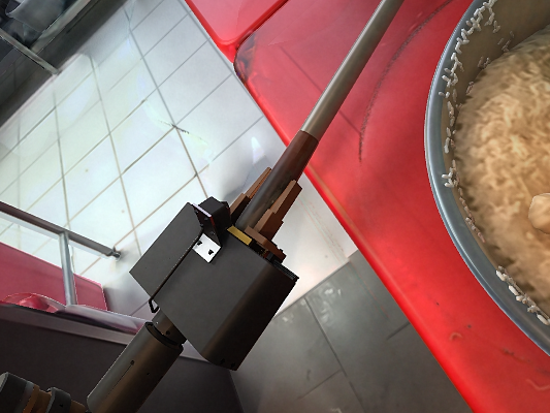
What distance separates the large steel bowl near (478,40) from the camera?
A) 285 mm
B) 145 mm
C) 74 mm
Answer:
A) 285 mm
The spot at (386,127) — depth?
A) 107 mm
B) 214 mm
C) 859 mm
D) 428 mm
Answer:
D) 428 mm
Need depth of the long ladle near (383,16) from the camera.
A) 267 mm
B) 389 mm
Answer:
B) 389 mm
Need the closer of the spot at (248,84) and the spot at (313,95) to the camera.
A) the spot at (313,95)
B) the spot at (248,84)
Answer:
A) the spot at (313,95)
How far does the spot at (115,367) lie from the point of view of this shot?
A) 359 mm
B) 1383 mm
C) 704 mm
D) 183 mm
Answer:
A) 359 mm
